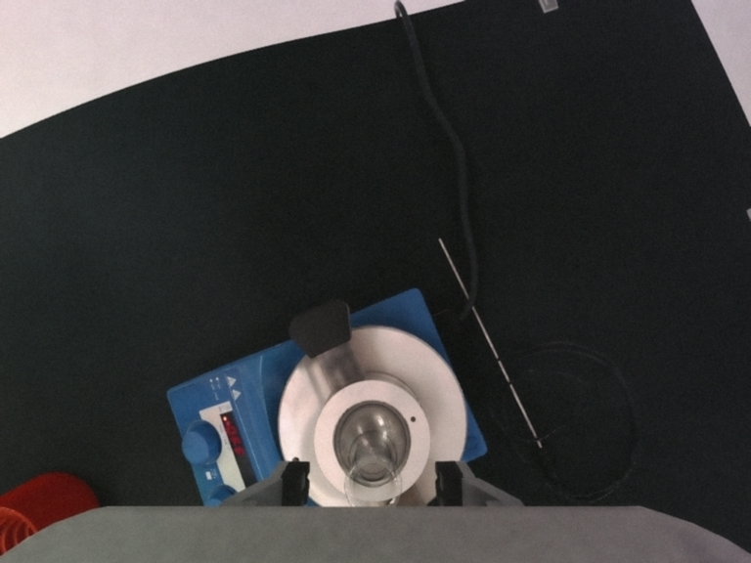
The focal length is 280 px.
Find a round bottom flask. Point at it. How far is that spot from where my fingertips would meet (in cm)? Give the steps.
Where the fingertips would meet: pixel (372, 474), depth ≈ 14.1 cm
Round bottom flask: pixel (385, 435), depth ≈ 16.1 cm
Forward = object depth - fingertip depth = 16.1 - 14.1 = 2.0 cm
Right of the fingertips ≈ 0.7 cm
Down from the fingertips ≈ -0.9 cm
Straight-line distance = sqrt(forward^2 + right^2 + down^2) = sqrt(2.0^2 + 0.7^2 + (-0.9)^2) = 2.3 cm
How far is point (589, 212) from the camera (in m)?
0.318
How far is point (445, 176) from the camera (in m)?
0.321
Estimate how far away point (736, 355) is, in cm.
30.6
